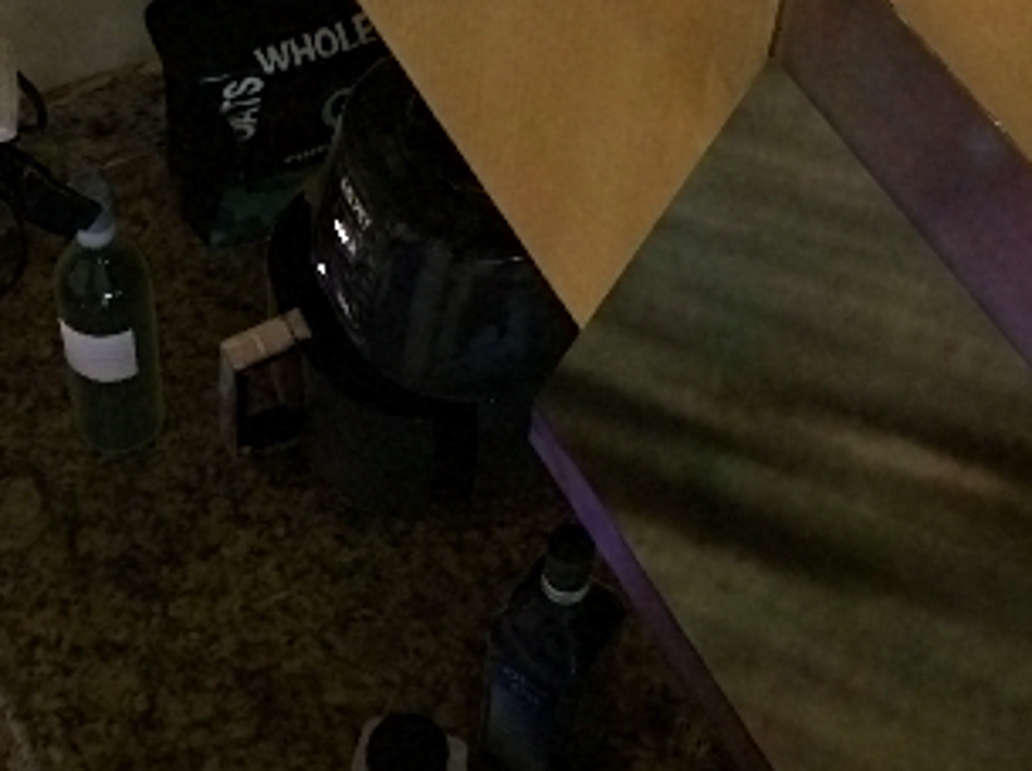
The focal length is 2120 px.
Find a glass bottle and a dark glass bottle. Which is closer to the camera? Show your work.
Glass bottle: at (120, 295), depth ≈ 160.5 cm
Dark glass bottle: at (539, 634), depth ≈ 143.0 cm
Depths: 143.0 < 160.5
Closer to the camera: dark glass bottle
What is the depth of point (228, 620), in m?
1.663
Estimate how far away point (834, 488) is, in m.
0.764
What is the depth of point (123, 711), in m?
1.606
